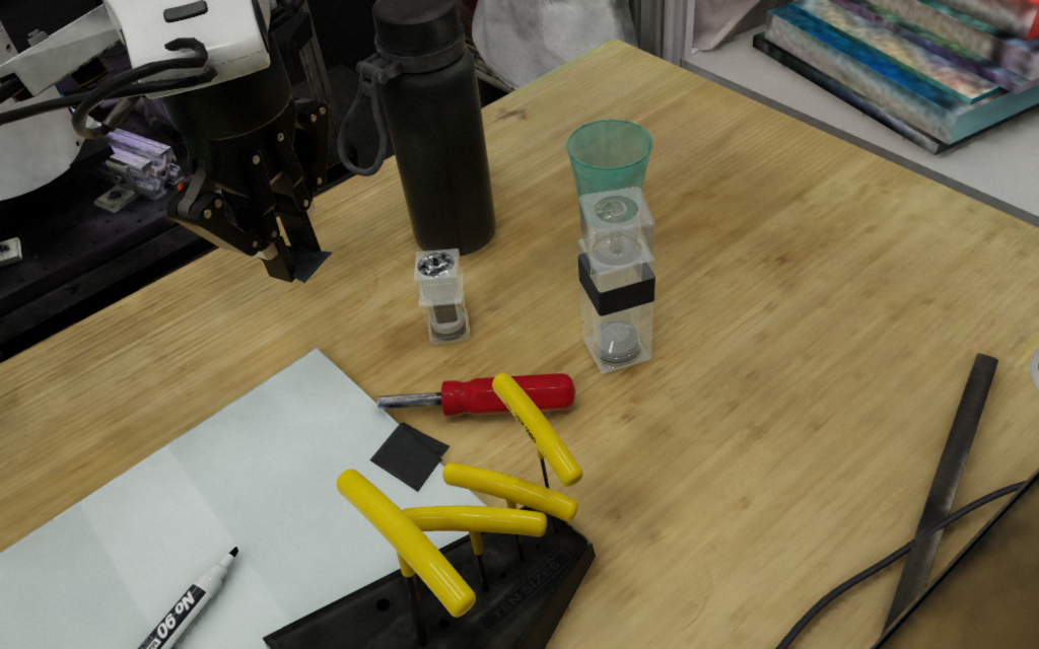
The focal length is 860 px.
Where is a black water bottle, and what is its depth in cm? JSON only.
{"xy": [447, 191], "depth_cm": 75.6}
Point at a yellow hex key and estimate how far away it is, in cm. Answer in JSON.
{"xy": [534, 520], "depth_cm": 46.6}
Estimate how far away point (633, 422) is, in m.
0.662
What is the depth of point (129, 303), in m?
0.808
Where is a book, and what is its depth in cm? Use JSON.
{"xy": [934, 111], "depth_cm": 92.1}
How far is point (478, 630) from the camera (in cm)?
52.2
